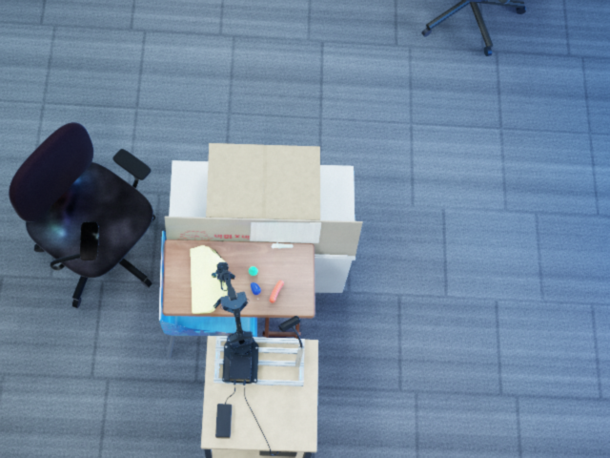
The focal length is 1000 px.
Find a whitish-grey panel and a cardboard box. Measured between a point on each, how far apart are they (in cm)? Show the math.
Whitish-grey panel: at (294, 231), depth ~ 438.6 cm
Cardboard box: at (261, 171), depth ~ 443.9 cm
Offset in the image plane ~ 30.4 cm
Depth offset = 443.9 - 438.6 = 5.3 cm
Straight-line distance = sqrt(offset in the image plane**2 + depth offset**2) = sqrt(30.4**2 + 5.3**2) = 30.9 cm
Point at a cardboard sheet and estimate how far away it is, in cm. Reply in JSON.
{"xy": [216, 229], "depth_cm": 437.4}
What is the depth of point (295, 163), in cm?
446.5
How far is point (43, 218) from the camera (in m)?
4.650
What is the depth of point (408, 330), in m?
5.018
